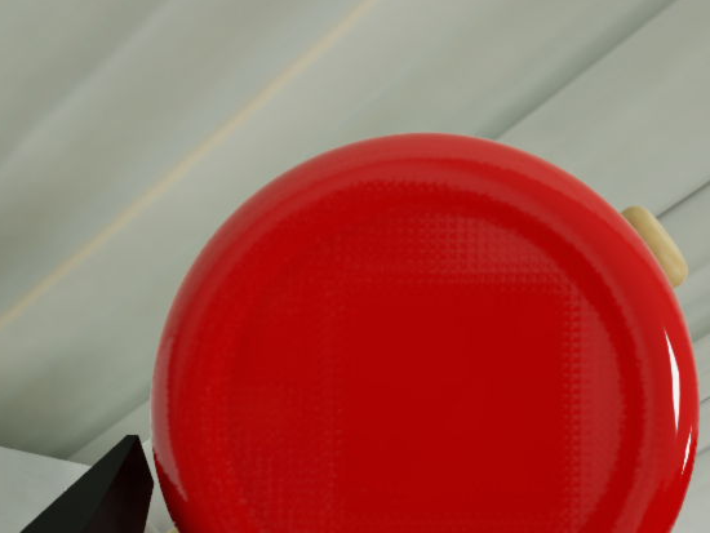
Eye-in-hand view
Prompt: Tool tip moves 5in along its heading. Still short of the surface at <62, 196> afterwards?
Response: Yes

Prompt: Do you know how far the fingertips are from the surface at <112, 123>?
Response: 8.6in

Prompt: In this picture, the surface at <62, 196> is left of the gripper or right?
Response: Left

